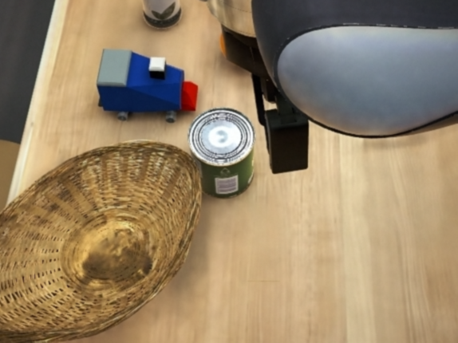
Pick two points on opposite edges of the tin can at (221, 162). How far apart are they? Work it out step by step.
Physical span ≈ 9.8 cm
Endpoints: (221, 107), (221, 199)
Span in the image = 199 - 107 = 92 px
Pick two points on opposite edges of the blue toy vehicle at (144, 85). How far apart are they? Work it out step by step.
Physical span ≈ 11.8 cm
Endpoints: (96, 84), (197, 88)
Span in the image = √((197 - 96)² + (88 - 84)²) = 101 px
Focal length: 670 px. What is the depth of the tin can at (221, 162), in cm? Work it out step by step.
Depth = focal length × physical span / span in the image = 670 × 9.8 / 92 = 71.4 cm
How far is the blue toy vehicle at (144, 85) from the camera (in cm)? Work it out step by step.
Depth = focal length × physical span / span in the image = 670 × 11.8 / 101 = 78.3 cm
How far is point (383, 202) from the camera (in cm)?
70.2
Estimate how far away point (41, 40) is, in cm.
216.6
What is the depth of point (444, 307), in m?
0.643
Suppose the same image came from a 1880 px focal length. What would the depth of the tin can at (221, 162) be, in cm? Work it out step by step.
Depth = focal length × physical span / span in the image = 1880 × 9.8 / 92 = 200.3 cm
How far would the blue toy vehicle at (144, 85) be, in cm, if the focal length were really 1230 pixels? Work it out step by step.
Depth = focal length × physical span / span in the image = 1230 × 11.8 / 101 = 143.7 cm
